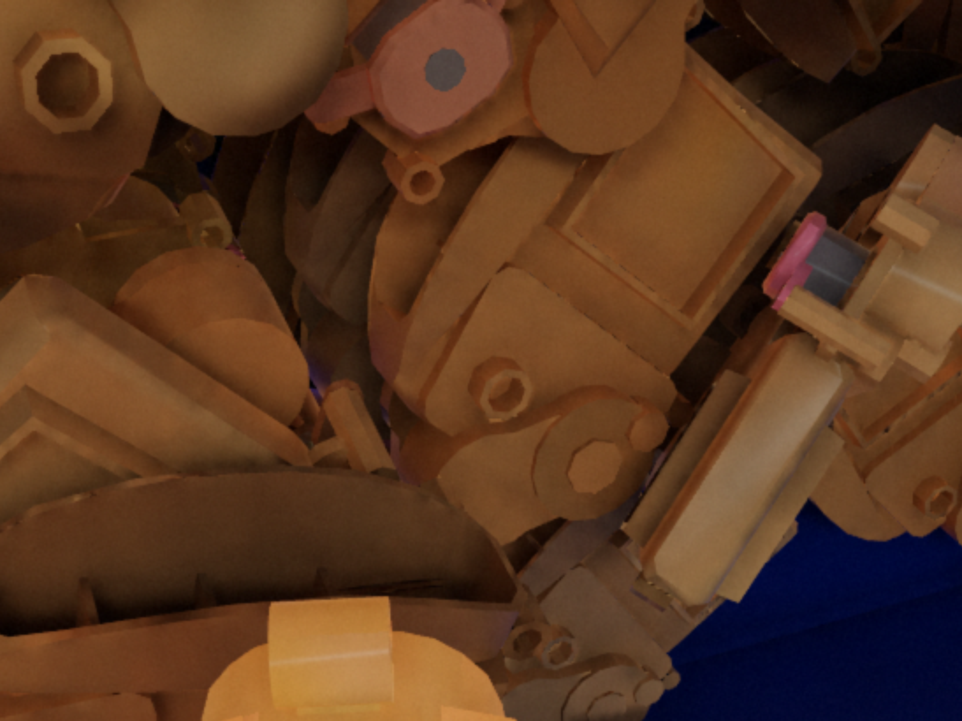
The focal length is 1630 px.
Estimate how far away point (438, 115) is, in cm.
23.9
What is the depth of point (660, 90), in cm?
26.2
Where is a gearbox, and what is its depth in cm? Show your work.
Location: (918, 262)
Endpoints: (685, 604), (957, 135)
Size in the image = sqrt((957 - 685)^2 + (604 - 135)^2) = 542 px
Actual size ≈ 10.2 cm
Depth = focal length * actual size / size in the image = 1630 * 10.2 / 542 = 30.7 cm
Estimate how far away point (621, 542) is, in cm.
42.6
